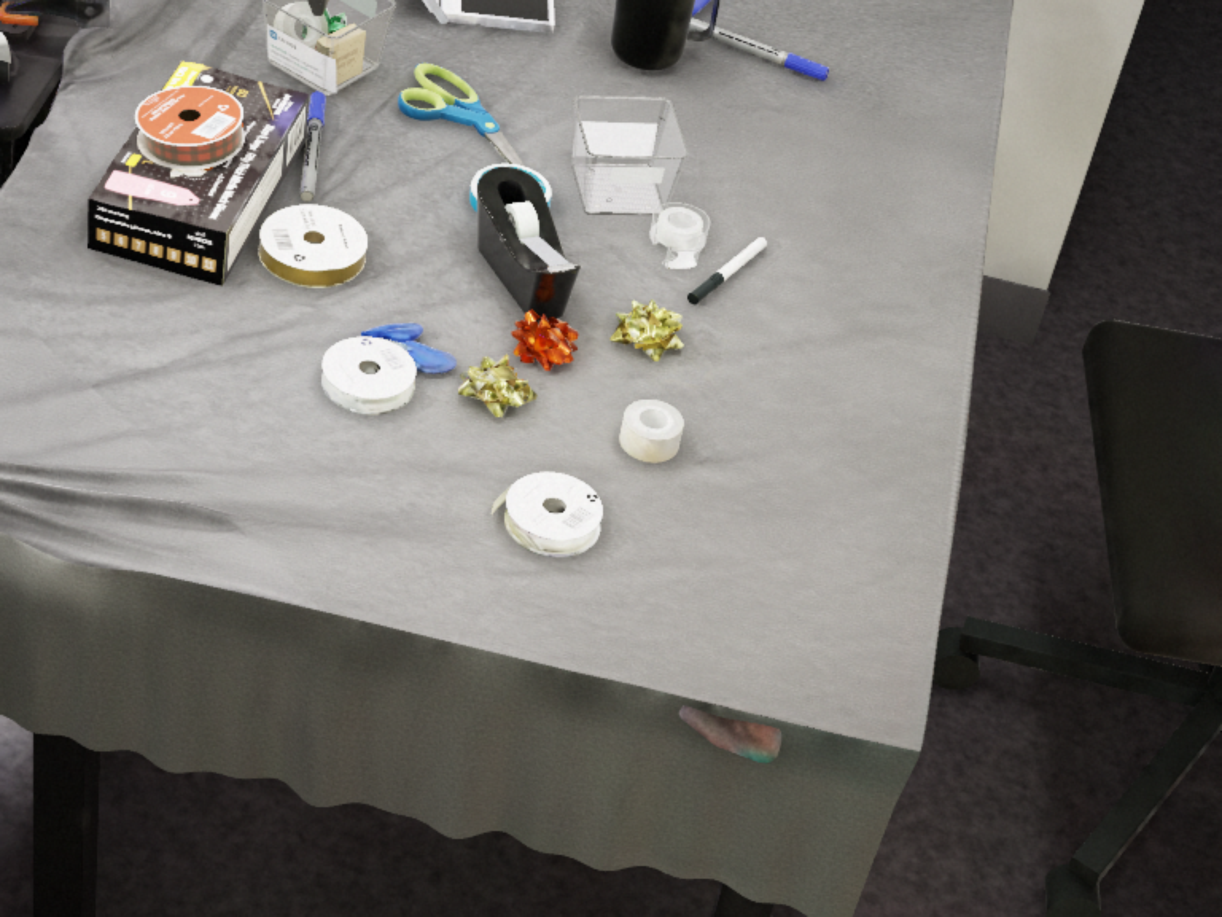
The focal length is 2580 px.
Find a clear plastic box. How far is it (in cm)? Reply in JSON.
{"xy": [619, 140], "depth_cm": 255.6}
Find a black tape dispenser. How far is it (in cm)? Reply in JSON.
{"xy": [537, 265], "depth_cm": 236.0}
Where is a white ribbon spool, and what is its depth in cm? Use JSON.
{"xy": [568, 507], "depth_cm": 216.8}
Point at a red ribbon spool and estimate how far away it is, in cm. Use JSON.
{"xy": [196, 126], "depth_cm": 236.8}
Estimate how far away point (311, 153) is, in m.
2.492
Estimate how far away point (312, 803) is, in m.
2.225
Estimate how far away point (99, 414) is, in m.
2.197
